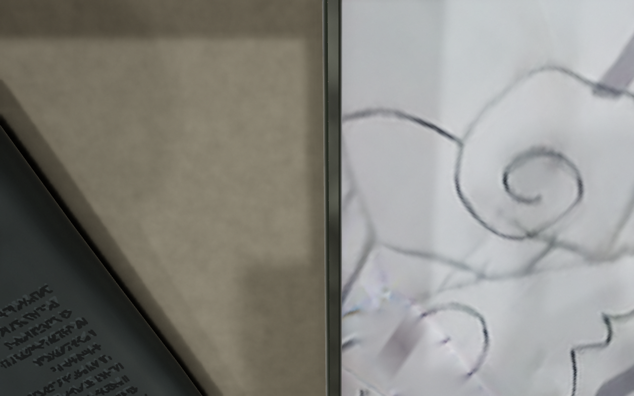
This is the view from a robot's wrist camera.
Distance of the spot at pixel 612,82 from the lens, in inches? I'd say 4.4 inches.
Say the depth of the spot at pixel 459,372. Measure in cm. It's 13.4 centimetres away.
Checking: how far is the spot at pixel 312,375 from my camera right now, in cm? The depth is 13.1 centimetres.
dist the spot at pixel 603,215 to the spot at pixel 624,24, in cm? roughly 4.6 centimetres
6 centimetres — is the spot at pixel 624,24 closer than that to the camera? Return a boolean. false
